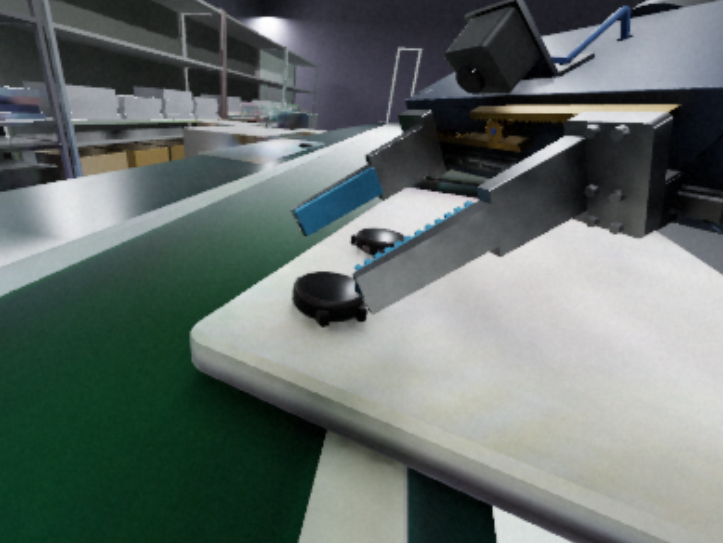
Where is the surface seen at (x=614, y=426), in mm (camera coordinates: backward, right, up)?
(-164, 101, -66)

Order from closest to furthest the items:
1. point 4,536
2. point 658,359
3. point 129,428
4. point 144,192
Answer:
point 4,536, point 129,428, point 658,359, point 144,192

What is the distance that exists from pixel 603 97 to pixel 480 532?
0.159m

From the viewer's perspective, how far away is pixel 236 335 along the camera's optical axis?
17.2 cm

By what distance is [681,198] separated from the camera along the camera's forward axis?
0.398ft

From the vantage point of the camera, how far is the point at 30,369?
16.6cm

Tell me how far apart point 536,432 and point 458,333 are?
0.068 m

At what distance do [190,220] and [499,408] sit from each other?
1.347ft

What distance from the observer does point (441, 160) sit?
0.686 ft

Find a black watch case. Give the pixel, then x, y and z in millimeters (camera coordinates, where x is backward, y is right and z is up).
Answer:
[311, 300], at (-190, -31, -17)

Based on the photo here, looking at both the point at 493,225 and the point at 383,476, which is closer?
the point at 493,225

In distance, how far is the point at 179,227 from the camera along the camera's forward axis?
1.299 ft

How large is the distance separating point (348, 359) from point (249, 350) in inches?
1.92

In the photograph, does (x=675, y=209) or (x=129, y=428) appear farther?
(x=129, y=428)

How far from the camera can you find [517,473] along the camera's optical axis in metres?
0.135

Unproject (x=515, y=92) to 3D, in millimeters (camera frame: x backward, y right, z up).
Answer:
(-159, 60, 74)

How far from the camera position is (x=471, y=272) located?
0.303 m

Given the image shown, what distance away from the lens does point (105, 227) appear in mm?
349
